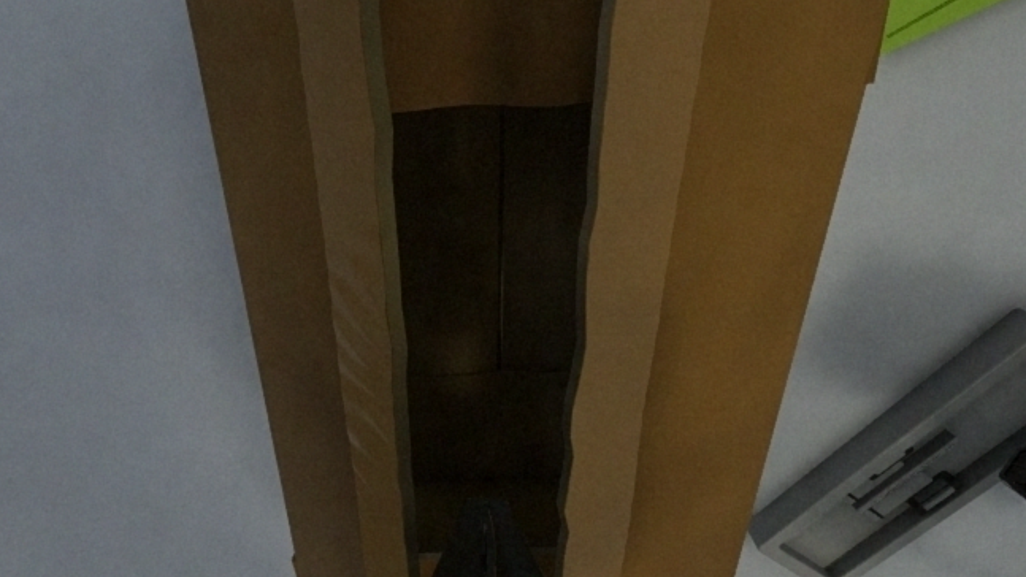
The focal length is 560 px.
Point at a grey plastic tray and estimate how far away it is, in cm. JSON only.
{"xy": [936, 477], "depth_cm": 27.7}
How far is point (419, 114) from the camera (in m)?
0.22
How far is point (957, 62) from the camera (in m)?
0.21
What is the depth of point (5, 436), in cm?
29.7
